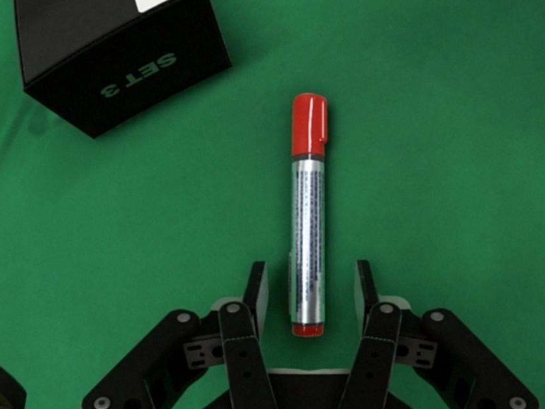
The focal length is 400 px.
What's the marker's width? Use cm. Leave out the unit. 1.7
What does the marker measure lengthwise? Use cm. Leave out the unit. 12.6
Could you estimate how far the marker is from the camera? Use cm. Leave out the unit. 19.1
